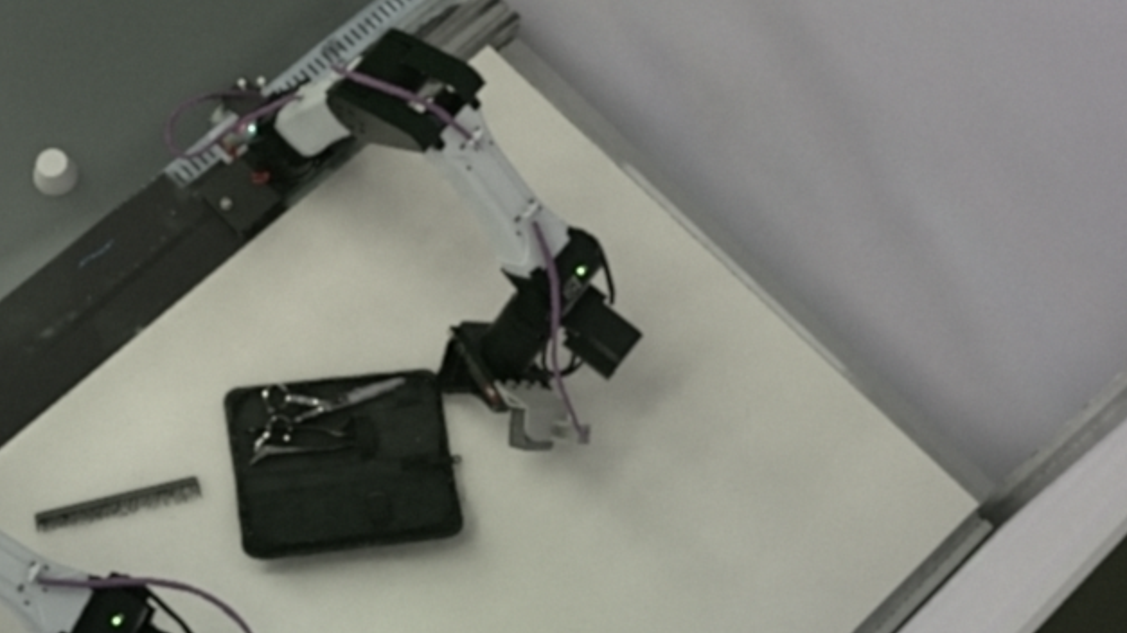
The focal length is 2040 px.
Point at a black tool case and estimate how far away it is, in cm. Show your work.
Location: (408, 464)
Edges: (233, 475), (450, 450)
Span in pixels = √((450 - 233)² + (475 - 450)²) = 218 px
Physical span ≈ 22.4 cm
Distance from the camera = focal length × physical span / span in pixels = 2040 × 22.4 / 218 = 209.6 cm
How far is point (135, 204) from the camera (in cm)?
223.1
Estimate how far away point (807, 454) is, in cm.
210.3
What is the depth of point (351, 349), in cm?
215.7
